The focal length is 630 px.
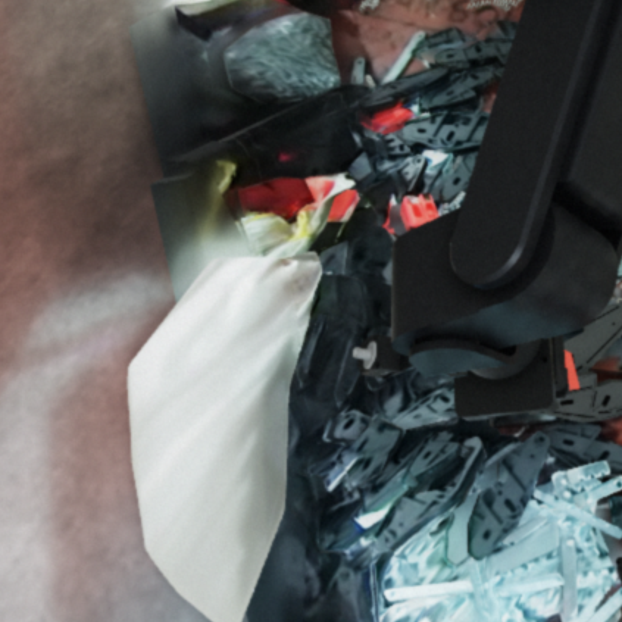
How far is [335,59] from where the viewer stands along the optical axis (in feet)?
2.653

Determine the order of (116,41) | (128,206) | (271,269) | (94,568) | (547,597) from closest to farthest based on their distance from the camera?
(547,597) → (271,269) → (94,568) → (128,206) → (116,41)

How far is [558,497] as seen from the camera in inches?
20.75

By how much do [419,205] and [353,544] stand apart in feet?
1.128

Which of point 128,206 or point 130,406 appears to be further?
point 128,206

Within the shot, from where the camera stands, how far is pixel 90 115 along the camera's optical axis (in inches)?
36.02

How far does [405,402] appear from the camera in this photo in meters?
0.600

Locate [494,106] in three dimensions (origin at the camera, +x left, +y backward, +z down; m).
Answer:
(-0.086, -0.298, -0.094)

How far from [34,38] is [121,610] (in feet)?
2.715

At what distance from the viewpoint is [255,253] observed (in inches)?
27.01

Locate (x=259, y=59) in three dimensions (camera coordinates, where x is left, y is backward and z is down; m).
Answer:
(0.061, -0.815, -0.307)

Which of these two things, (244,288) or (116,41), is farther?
(116,41)

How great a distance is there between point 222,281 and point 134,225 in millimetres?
239

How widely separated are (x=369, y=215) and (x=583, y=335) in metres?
0.246

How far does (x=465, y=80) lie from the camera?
721 millimetres

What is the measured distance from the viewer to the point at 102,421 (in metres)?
0.730

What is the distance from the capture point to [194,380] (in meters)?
0.626

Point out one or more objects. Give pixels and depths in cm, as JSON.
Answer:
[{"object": "dark elongated plate", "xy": [447, 58], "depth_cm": 73.9}]
